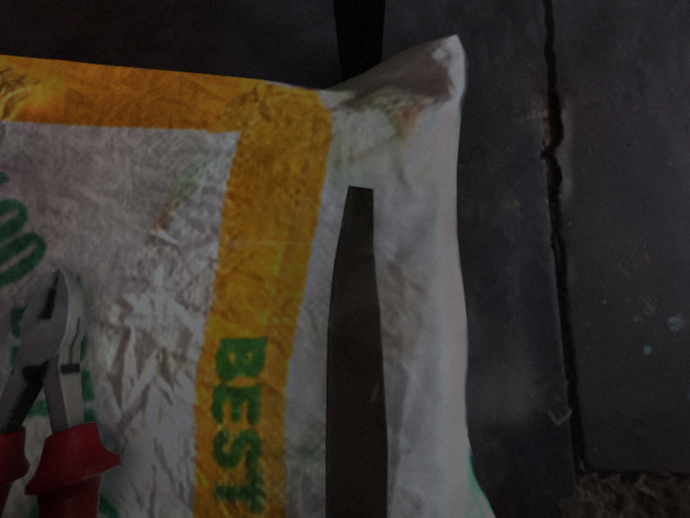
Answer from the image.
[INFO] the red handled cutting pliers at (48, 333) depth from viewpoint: 6.5 inches
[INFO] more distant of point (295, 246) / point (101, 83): point (101, 83)
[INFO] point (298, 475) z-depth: 6.1 inches
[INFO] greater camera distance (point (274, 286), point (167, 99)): point (167, 99)
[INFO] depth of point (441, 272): 6.1 inches
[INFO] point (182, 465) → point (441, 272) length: 5.8 inches
